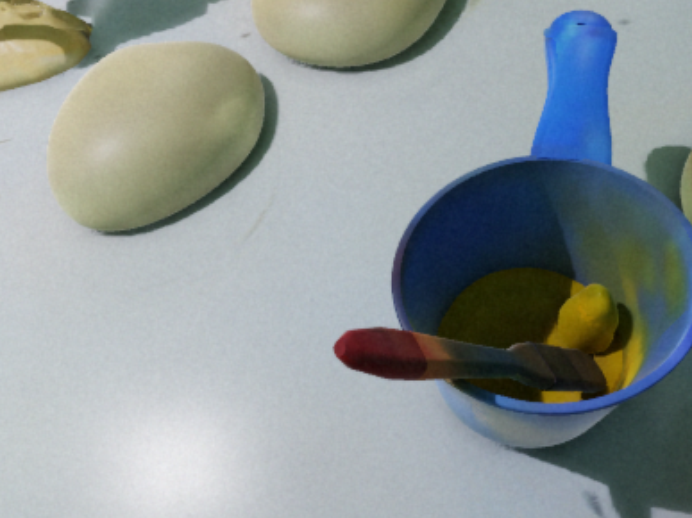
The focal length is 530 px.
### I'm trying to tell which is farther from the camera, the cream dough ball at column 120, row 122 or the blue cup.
The cream dough ball

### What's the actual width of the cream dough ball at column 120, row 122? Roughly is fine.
~21 cm

